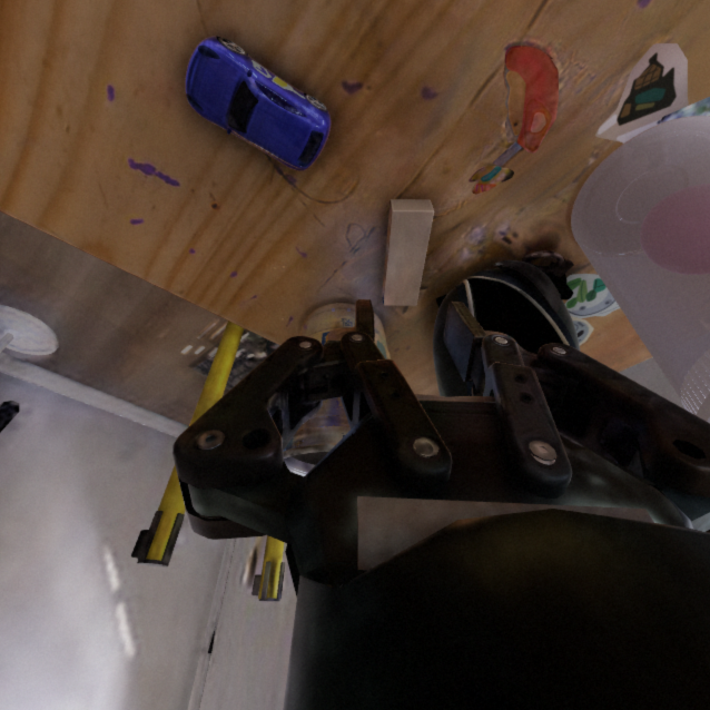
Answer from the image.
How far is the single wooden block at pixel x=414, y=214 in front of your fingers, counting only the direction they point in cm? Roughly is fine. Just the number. 5
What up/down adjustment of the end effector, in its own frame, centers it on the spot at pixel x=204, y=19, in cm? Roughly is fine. up 13
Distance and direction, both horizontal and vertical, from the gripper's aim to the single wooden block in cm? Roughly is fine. right 1; up 4
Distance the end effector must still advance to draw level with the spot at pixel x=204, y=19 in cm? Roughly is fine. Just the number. 4
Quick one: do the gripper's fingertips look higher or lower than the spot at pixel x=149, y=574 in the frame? higher
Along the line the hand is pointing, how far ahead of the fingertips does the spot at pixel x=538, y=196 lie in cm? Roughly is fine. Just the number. 6
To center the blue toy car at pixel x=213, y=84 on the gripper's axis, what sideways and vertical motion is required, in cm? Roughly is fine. left 9; up 10
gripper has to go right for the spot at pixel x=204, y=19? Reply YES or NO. NO
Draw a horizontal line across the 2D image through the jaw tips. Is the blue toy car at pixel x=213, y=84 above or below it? above
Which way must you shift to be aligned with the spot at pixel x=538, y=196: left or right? right
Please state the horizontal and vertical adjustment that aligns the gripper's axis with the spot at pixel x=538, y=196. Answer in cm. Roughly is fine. right 8; up 5
